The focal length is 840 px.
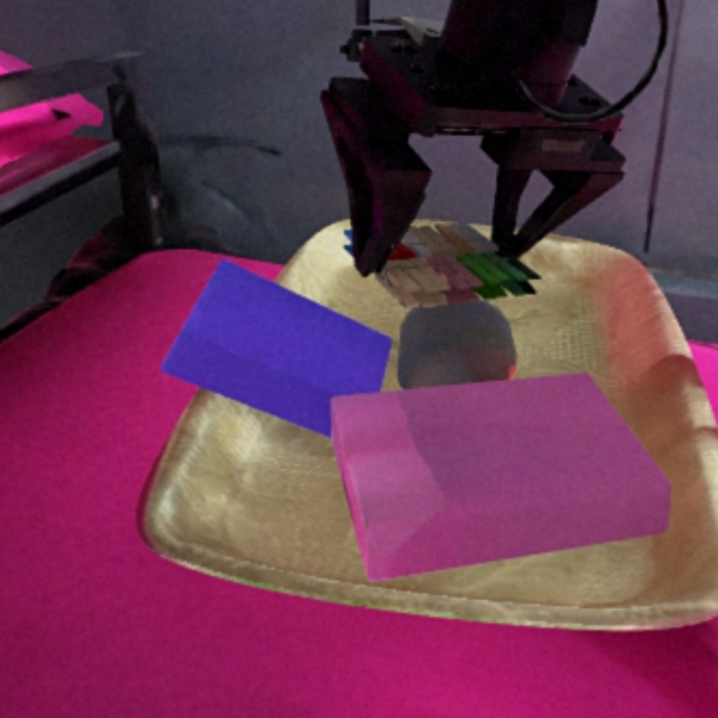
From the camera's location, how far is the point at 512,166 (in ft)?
1.114

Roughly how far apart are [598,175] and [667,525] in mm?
154

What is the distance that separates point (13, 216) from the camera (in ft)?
1.653

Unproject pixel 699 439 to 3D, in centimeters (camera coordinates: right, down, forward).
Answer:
(15.1, 3.6, 35.6)

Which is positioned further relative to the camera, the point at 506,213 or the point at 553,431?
the point at 506,213

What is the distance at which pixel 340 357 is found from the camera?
1.291ft

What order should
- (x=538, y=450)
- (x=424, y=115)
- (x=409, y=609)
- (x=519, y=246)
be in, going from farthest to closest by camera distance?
(x=519, y=246) → (x=538, y=450) → (x=424, y=115) → (x=409, y=609)

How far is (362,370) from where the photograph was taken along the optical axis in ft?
1.295

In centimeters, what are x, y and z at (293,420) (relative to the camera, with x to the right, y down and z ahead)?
(-2.6, 2.6, 38.4)

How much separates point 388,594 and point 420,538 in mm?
32

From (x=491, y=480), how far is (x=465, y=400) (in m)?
0.053

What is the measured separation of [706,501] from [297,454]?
176mm

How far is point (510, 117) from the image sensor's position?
323 mm

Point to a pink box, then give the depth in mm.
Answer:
[426,471], 331 mm

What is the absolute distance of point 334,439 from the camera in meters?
0.370

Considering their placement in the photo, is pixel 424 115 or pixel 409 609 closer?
pixel 409 609

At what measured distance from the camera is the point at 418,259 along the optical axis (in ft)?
1.294

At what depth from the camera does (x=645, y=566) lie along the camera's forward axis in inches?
12.89
